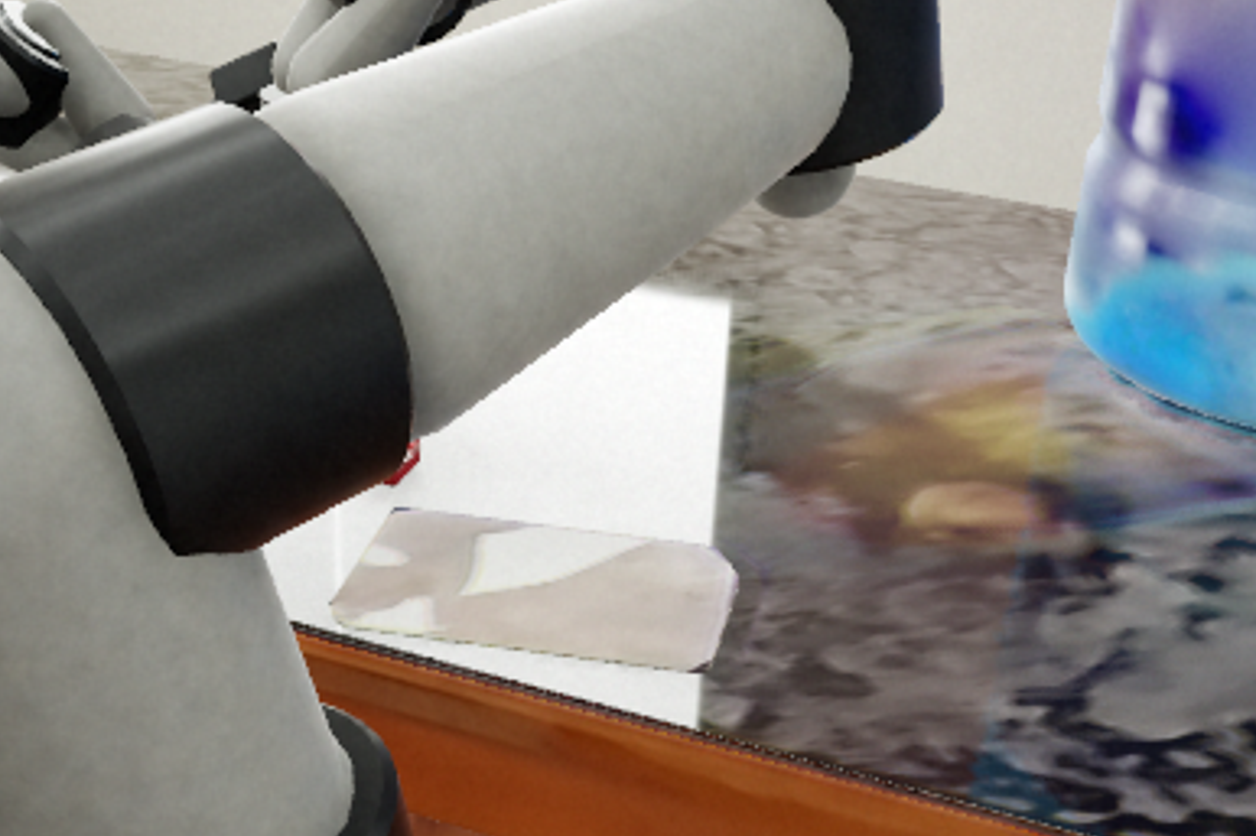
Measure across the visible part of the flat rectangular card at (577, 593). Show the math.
Physical size ≈ 15.2 cm
Endpoints: (355, 564), (728, 613)
Apparent size = √((728 − 355)² + (613 − 564)²) = 376 px
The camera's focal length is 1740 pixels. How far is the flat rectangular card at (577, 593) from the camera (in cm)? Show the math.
Distance from the camera = focal length × physical size ÷ apparent size = 1740 × 15.2 ÷ 376 = 70.3 cm
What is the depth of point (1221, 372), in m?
0.866
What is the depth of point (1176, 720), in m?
0.645
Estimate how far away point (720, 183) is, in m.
0.423
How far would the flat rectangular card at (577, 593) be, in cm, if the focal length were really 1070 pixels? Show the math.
Distance from the camera = focal length × physical size ÷ apparent size = 1070 × 15.2 ÷ 376 = 43.3 cm
